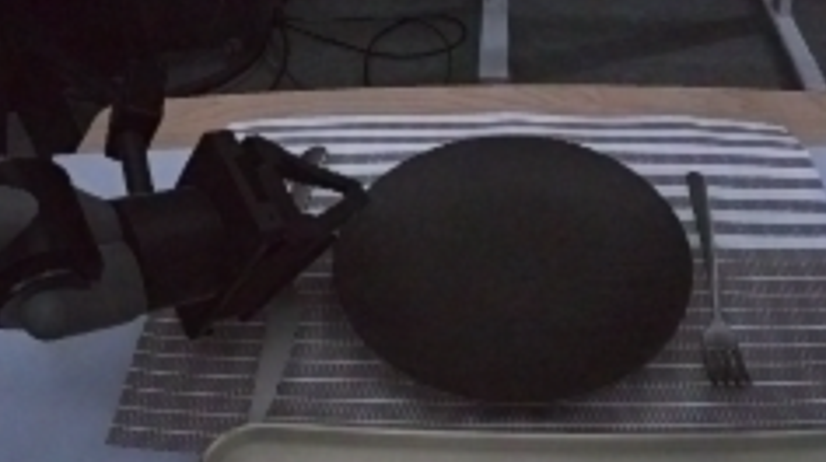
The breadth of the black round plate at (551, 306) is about 0.208 metres.
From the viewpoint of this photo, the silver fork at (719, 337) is 0.402 metres away.
